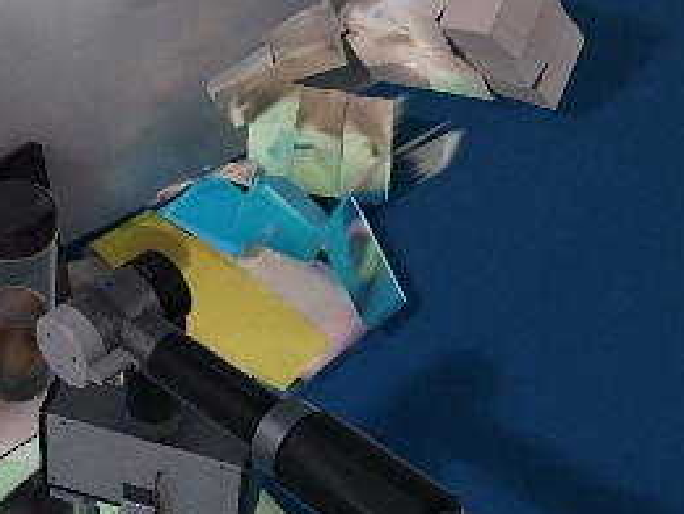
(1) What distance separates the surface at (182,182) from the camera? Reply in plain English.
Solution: The distance between the camera and the surface at (182,182) comes out to 1.67 m.
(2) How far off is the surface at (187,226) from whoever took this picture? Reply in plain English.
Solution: The distance between the lens and the surface at (187,226) is 1.68 m.
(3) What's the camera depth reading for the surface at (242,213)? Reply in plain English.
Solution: The depth of the surface at (242,213) is 1.63 m.
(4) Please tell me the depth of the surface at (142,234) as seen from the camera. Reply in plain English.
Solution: The surface at (142,234) lies at roughly 1.68 m from the camera.
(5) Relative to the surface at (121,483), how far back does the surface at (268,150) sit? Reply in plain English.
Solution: Measured from the camera, the surface at (268,150) sits behind the surface at (121,483) by 0.42 m.
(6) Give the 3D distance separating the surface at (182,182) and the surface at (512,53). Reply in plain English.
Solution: In the real scene, the surface at (182,182) and the surface at (512,53) are separated by 0.32 m, point to point.
